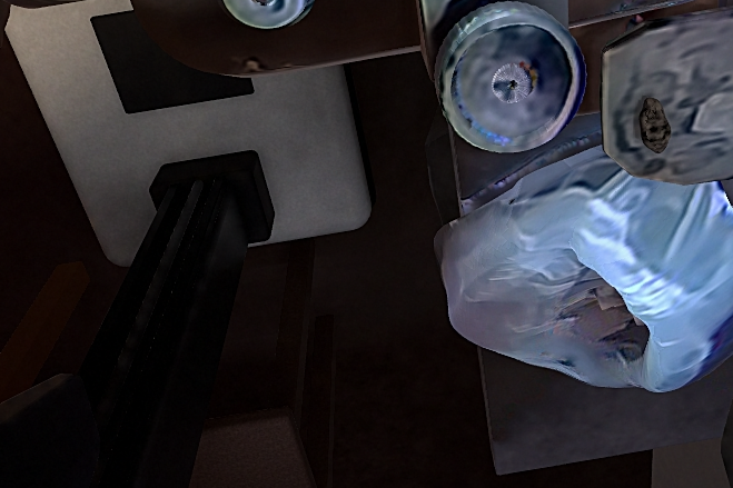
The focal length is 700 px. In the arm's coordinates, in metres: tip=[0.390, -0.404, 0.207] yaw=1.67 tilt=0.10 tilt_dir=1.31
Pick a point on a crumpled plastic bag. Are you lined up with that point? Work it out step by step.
Crumpled plastic bag: at (647, 292)
Going straight down, the gripper lands at: (373, 33)
Offset right in the image ≈ 0.168 m
Offset up in the image ≈ -0.193 m
Image right, in the arm's axes = (cos(yaw), sin(yaw)) = (cos(1.67), sin(1.67)) = (-0.099, 0.995)
Image up, in the arm's axes = (-sin(yaw), cos(yaw)) = (-0.995, -0.099)
Move = offset right × image right + offset up × image up = 0.168 × (-0.099, 0.995) + (-0.193) × (-0.995, -0.099) = (0.175, 0.186) m
Target = tip + move = (0.390, -0.404) + (0.175, 0.186) = (0.565, -0.218) m
Distance to move = √(0.175² + 0.186²) = 0.255 m
Lined up (within 0.02 m)? 0.255 ≥ 0.02, so no
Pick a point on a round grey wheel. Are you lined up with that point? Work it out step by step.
Round grey wheel: at (501, 99)
Going straight down, the gripper lands at: (373, 33)
Offset right in the image ≈ 0.041 m
Offset up in the image ≈ -0.011 m
Image right, in the arm's axes = (cos(yaw), sin(yaw)) = (cos(1.67), sin(1.67)) = (-0.099, 0.995)
Image up, in the arm's axes = (-sin(yaw), cos(yaw)) = (-0.995, -0.099)
Move = offset right × image right + offset up × image up = 0.041 × (-0.099, 0.995) + (-0.011) × (-0.995, -0.099) = (0.007, 0.042) m
Target = tip + move = (0.390, -0.404) + (0.007, 0.042) = (0.397, -0.362) m
Distance to move = √(0.007² + 0.042²) = 0.043 m
Lined up (within 0.02 m)? 0.043 ≥ 0.02, so no
